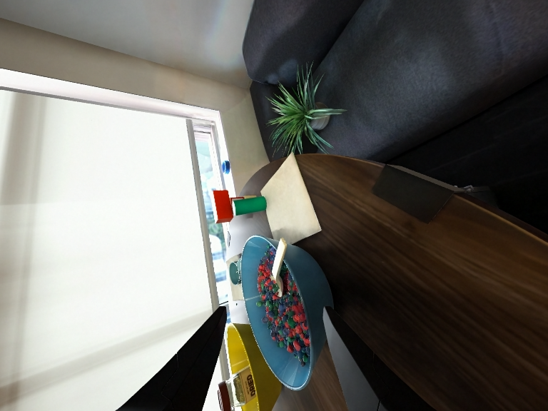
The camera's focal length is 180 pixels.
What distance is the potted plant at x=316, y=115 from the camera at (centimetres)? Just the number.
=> 87.5
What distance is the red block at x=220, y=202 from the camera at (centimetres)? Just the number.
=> 33.5
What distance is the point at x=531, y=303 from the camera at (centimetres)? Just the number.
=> 9.6
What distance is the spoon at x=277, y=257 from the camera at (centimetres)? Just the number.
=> 18.3
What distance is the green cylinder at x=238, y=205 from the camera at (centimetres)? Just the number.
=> 31.5
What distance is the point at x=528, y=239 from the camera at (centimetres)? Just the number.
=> 9.5
